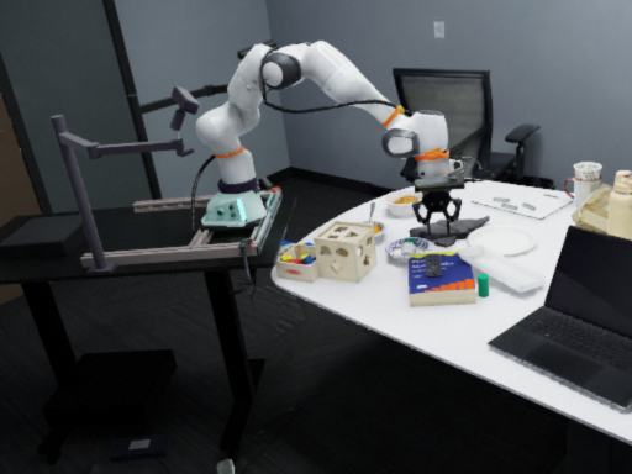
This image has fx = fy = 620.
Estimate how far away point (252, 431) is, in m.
2.487
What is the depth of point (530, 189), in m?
2.395
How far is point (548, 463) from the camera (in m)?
2.152
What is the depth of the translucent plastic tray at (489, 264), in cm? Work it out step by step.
Real size ≈ 25.0 cm
Edge pixels: (460, 249), (537, 286)
Size in pixels = √((537 − 460)² + (286 − 249)²) = 85 px
Distance from the camera = focal length × real size ÷ size in pixels = 620 × 25.0 ÷ 85 = 182.4 cm
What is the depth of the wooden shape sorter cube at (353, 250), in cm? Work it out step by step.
Real size ≈ 18.8 cm
Edge pixels: (316, 254), (375, 249)
Size in pixels = √((375 − 316)² + (254 − 249)²) = 59 px
Distance from the camera = focal length × real size ÷ size in pixels = 620 × 18.8 ÷ 59 = 197.6 cm
